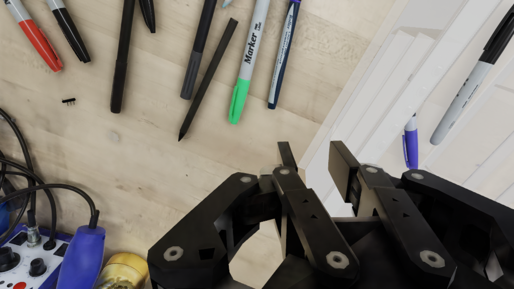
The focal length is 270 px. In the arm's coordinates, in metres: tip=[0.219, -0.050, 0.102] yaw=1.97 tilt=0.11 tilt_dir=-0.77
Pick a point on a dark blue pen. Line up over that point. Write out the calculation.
Dark blue pen: pixel (286, 38)
Going straight down, the gripper lands at: (297, 101)
Error right in the image ≈ -0.014 m
Error up in the image ≈ 0.062 m
Image right, in the arm's axes = (cos(yaw), sin(yaw)) = (cos(1.97), sin(1.97)) = (-0.389, 0.921)
Image up, in the arm's axes = (-sin(yaw), cos(yaw)) = (-0.921, -0.389)
Move = error right · image right + error up · image up = -0.014 · (-0.389, 0.921) + 0.062 · (-0.921, -0.389) = (-0.052, -0.037) m
Goal = tip + move = (0.219, -0.050) + (-0.052, -0.037) = (0.167, -0.087) m
Distance to move = √((-0.052)² + (-0.037)²) = 0.064 m
Lined up already (within 0.02 m)? 0.064 ≥ 0.02, so no
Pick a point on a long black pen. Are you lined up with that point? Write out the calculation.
Long black pen: pixel (203, 30)
Going straight down, the gripper lands at: (297, 101)
Error right in the image ≈ -0.090 m
Error up in the image ≈ 0.069 m
Image right, in the arm's axes = (cos(yaw), sin(yaw)) = (cos(1.97), sin(1.97)) = (-0.389, 0.921)
Image up, in the arm's axes = (-sin(yaw), cos(yaw)) = (-0.921, -0.389)
Move = error right · image right + error up · image up = -0.090 · (-0.389, 0.921) + 0.069 · (-0.921, -0.389) = (-0.029, -0.110) m
Goal = tip + move = (0.219, -0.050) + (-0.029, -0.110) = (0.190, -0.160) m
Distance to move = √((-0.029)² + (-0.110)²) = 0.114 m
Lined up (within 0.02 m)? 0.114 ≥ 0.02, so no
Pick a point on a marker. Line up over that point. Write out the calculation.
Marker: pixel (254, 35)
Going straight down, the gripper lands at: (297, 101)
Error right in the image ≈ -0.044 m
Error up in the image ≈ 0.064 m
Image right, in the arm's axes = (cos(yaw), sin(yaw)) = (cos(1.97), sin(1.97)) = (-0.389, 0.921)
Image up, in the arm's axes = (-sin(yaw), cos(yaw)) = (-0.921, -0.389)
Move = error right · image right + error up · image up = -0.044 · (-0.389, 0.921) + 0.064 · (-0.921, -0.389) = (-0.042, -0.065) m
Goal = tip + move = (0.219, -0.050) + (-0.042, -0.065) = (0.177, -0.115) m
Distance to move = √((-0.042)² + (-0.065)²) = 0.077 m
Lined up already (within 0.02 m)? 0.077 ≥ 0.02, so no
